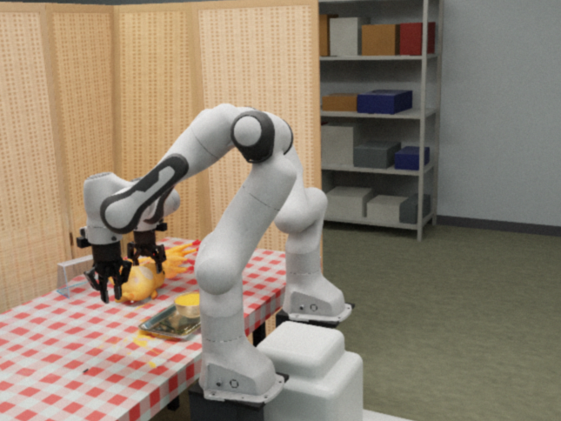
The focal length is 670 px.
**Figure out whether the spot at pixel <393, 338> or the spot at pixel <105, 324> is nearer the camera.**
spot at pixel <105, 324>

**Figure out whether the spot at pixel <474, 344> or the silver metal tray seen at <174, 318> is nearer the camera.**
silver metal tray seen at <174, 318>

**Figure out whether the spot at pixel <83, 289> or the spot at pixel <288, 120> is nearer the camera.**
spot at pixel <83, 289>

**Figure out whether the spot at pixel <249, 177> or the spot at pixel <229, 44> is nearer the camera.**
spot at pixel <249, 177>

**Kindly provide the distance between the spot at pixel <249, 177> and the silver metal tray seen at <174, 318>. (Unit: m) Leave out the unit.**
0.74

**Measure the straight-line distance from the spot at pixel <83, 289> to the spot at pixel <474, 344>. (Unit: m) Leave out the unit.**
2.04

